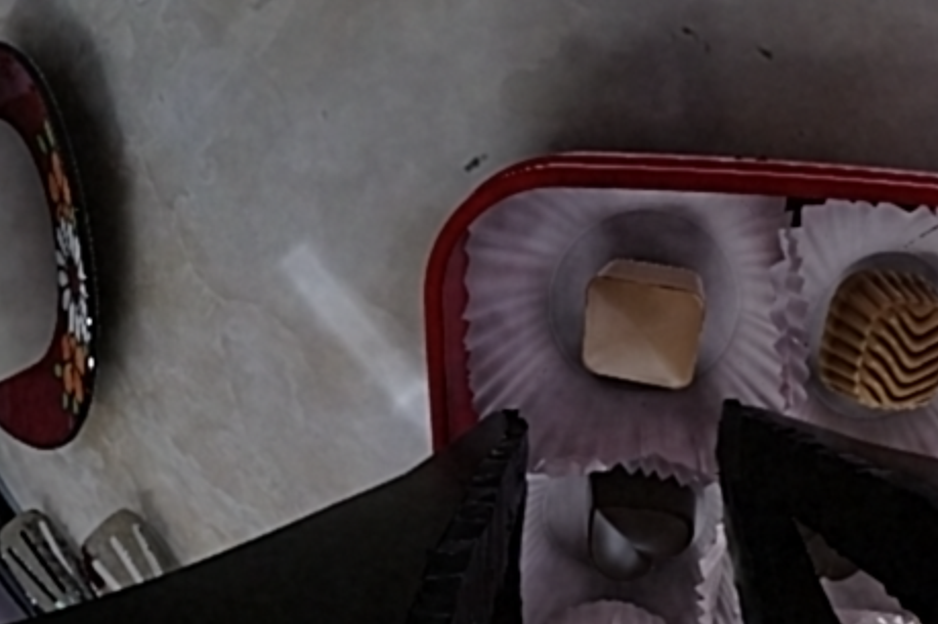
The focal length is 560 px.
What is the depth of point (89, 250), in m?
0.13
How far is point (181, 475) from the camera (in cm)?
16.1
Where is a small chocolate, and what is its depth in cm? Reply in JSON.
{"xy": [637, 303], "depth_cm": 10.8}
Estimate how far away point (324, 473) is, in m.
0.15
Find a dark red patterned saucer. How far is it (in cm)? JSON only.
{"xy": [48, 395], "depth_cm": 14.9}
